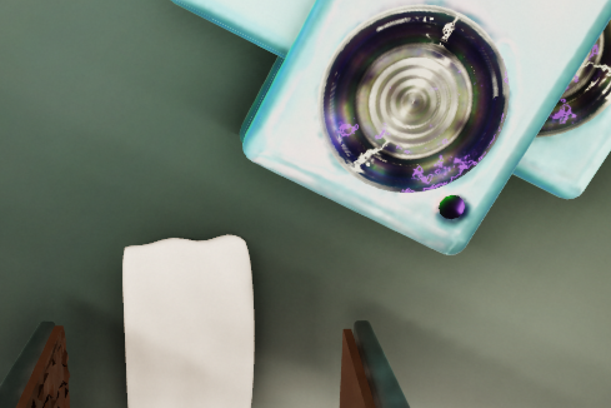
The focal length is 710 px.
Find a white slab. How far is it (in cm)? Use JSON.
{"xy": [175, 358], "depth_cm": 19.3}
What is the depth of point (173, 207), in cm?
18.5
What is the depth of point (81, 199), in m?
0.18
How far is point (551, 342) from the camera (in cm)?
19.6
